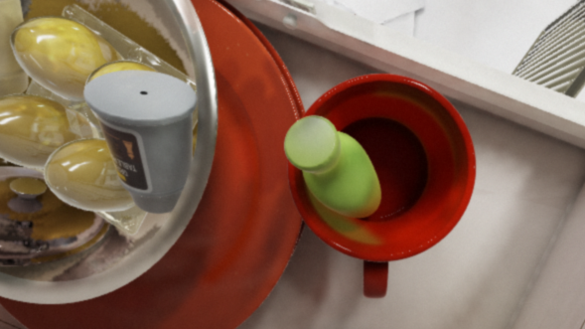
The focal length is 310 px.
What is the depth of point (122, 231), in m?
0.214
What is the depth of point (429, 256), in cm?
23.9
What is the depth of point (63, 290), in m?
0.161
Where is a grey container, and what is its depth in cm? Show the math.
Position in the image: (157, 154)
Edge pixels: (110, 154), (192, 119)
Span in the image = sqrt((192 - 110)^2 + (154 - 119)^2) = 89 px
Actual span: about 4.2 cm
Distance = focal length * actual span / span in the image = 310 * 4.2 / 89 = 14.6 cm
